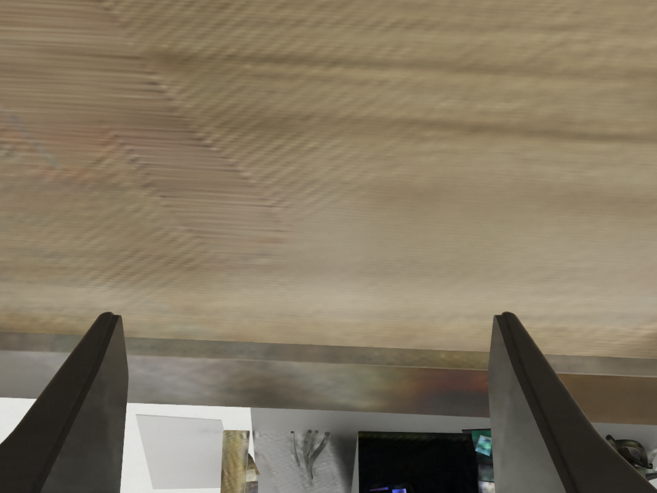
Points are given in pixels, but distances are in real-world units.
range the point at (116,294) to the point at (626,183): 16.5 cm
range to the point at (116,294): 29.9 cm
farther from camera (the point at (355,146) vs the point at (218,306)): the point at (218,306)
straight-line distance the point at (218,306) to the point at (130,212): 5.0 cm
distance from the point at (23,233) to the point at (77,107): 5.7 cm
camera distance the point at (23,233) minus the point at (77,107): 3.7 cm
viewer distance to the point at (130,212): 27.1 cm
the point at (626,183) observed depth: 26.0 cm
